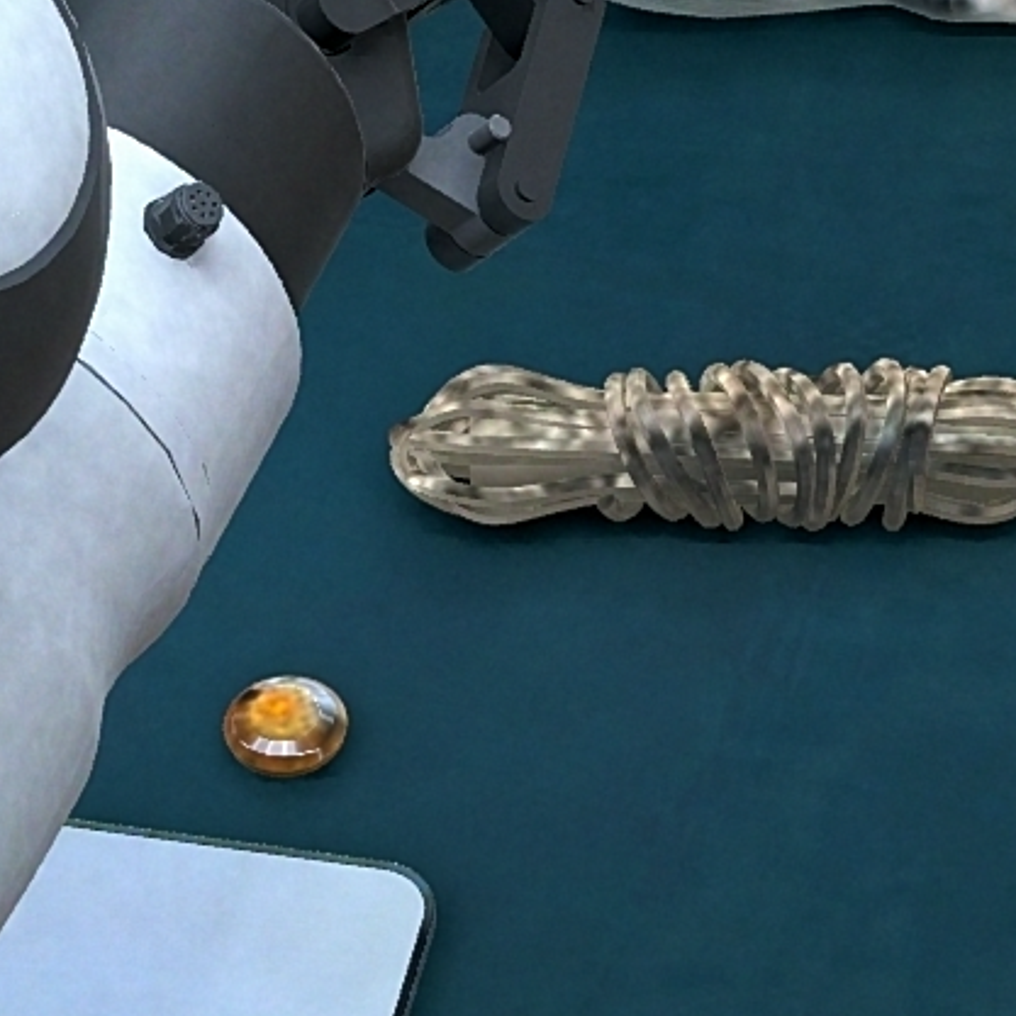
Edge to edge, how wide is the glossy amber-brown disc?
around 0.1 ft
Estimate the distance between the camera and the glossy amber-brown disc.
around 4.4 ft
